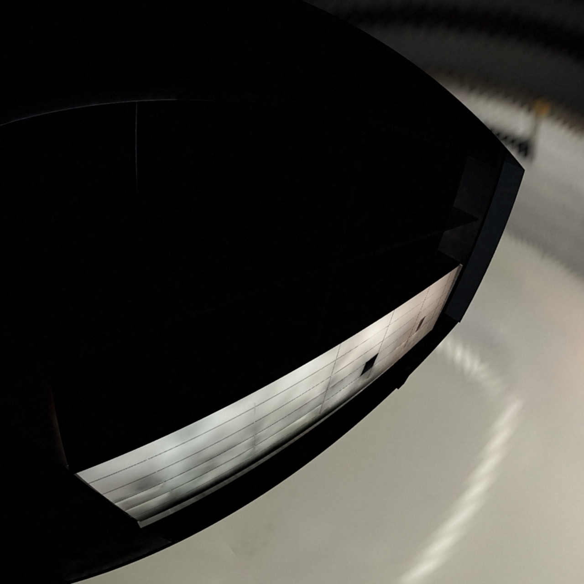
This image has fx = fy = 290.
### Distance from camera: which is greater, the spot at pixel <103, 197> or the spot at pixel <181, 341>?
the spot at pixel <181, 341>

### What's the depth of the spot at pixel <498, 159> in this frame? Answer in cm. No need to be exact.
~146 cm

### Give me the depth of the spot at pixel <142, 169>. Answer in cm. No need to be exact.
~59 cm

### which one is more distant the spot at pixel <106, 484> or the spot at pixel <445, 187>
the spot at pixel <445, 187>

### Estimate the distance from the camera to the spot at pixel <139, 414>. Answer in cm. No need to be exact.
~68 cm

